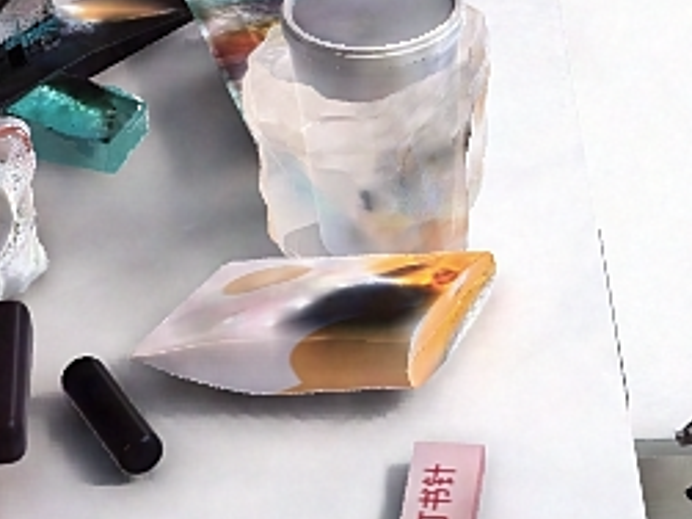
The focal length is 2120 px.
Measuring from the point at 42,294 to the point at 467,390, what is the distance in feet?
0.723

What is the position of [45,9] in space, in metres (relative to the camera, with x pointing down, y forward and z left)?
(-0.135, 1.159, 0.162)

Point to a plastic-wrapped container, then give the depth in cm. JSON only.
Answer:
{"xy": [343, 111], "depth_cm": 94.9}

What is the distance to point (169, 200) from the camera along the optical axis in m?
1.089

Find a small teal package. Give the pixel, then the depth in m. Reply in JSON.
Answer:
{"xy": [84, 125], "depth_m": 1.109}

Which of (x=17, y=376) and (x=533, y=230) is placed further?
(x=533, y=230)

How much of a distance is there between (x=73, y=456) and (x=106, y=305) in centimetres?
10.6

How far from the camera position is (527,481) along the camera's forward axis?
90.9 cm

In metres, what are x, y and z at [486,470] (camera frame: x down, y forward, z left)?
(0.091, 0.916, -0.061)

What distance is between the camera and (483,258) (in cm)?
98.1

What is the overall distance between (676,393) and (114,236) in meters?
0.505

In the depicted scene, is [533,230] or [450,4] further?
[533,230]

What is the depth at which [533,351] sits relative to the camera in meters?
0.976

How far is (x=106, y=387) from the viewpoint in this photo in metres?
0.942

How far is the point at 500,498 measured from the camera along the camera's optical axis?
35.51 inches

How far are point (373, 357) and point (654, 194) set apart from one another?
0.722 m

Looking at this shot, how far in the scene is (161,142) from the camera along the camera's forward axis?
1.131 m

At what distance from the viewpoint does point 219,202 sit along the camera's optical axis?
1.084m
